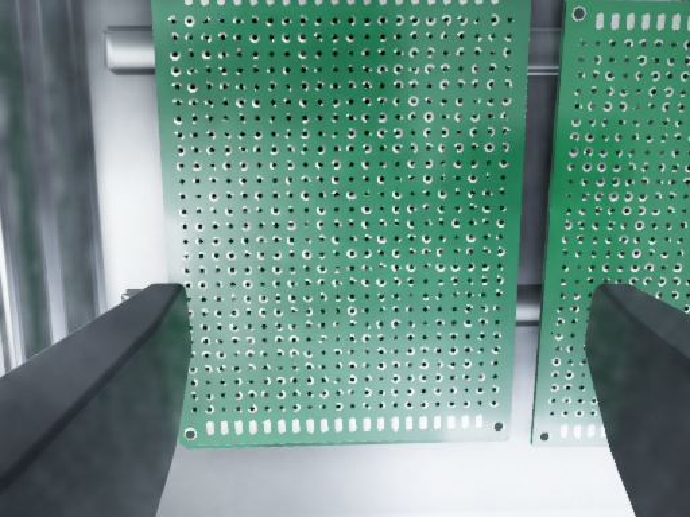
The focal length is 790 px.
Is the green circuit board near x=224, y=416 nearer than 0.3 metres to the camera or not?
yes

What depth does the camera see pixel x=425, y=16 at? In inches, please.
5.0 inches from the camera.

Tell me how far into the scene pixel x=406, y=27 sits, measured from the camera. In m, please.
Close to 0.126 metres.

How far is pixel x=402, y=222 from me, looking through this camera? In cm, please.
Around 13.4 centimetres.

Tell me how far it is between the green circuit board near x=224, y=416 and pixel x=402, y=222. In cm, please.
The distance is about 4.7 centimetres.

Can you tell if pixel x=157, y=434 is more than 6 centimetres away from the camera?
yes

